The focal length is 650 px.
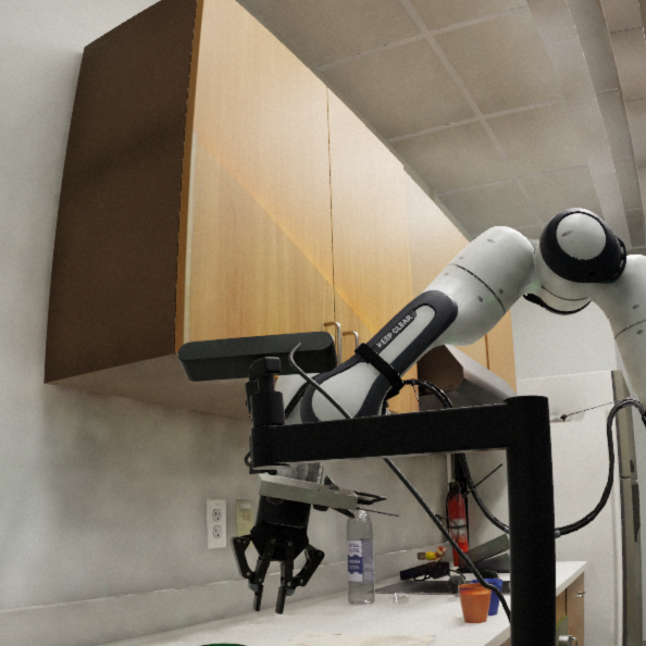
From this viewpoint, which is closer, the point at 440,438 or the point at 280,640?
the point at 440,438

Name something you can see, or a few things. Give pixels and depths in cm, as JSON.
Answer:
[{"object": "wooden cabinet", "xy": [268, 222], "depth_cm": 119.7}, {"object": "clear water bottle", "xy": [357, 548], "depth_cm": 166.7}]

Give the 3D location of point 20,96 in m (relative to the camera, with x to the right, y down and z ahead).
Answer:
(-0.591, -0.472, 1.156)

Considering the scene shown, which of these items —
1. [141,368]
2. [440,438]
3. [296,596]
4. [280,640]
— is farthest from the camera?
[296,596]

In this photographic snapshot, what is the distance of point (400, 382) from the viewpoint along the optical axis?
81.7cm

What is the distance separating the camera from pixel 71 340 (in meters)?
1.078

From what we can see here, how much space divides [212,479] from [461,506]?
1.523m

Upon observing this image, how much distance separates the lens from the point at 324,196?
4.654 ft

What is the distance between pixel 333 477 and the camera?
1971 mm

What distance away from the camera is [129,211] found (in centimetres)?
107.2

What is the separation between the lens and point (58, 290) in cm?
113.1

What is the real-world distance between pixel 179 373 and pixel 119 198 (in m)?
0.329

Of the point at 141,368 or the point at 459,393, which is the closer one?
the point at 141,368

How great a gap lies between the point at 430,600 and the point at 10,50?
1.702 m

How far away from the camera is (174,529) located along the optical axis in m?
1.332

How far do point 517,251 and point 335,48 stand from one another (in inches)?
64.80

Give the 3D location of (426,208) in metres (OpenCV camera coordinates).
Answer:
(0.331, -0.375, 2.071)

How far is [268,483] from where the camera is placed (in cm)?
79.7
